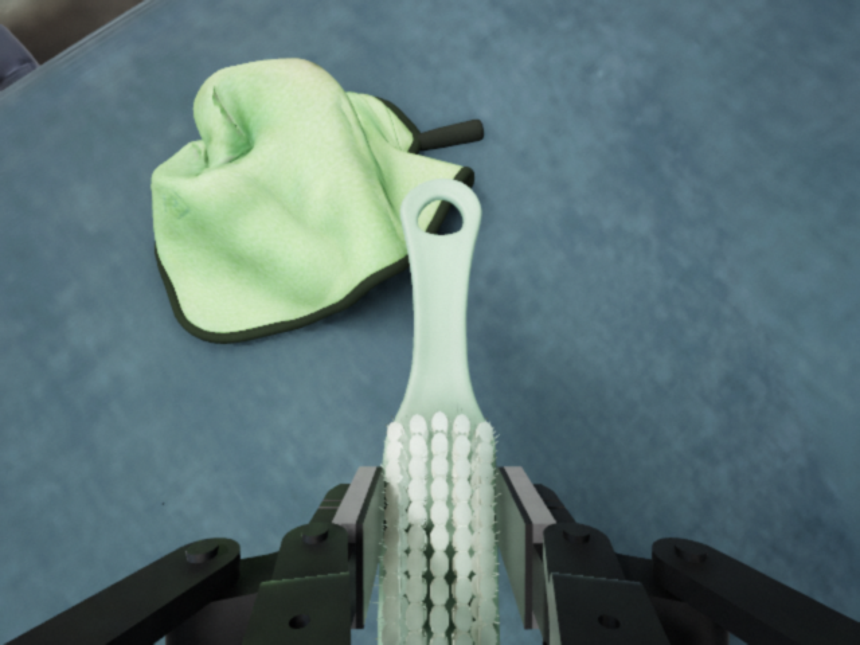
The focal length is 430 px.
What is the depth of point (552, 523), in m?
0.089
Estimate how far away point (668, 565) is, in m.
0.073
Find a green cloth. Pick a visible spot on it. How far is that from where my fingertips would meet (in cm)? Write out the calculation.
Where the fingertips would meet: at (440, 509), depth ≈ 12.0 cm
Green cloth: at (307, 171), depth ≈ 23.8 cm
Forward = object depth − fingertip depth = 23.8 − 12.0 = 11.8 cm
Right of the fingertips ≈ -7.0 cm
Down from the fingertips ≈ -13.5 cm
Distance = √(forward² + right² + down²) = √(11.8² + (-7.0)² + (-13.5)²) = 19.2 cm
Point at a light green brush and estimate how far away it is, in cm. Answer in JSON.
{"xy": [441, 573], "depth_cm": 11.0}
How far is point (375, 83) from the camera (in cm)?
33.3
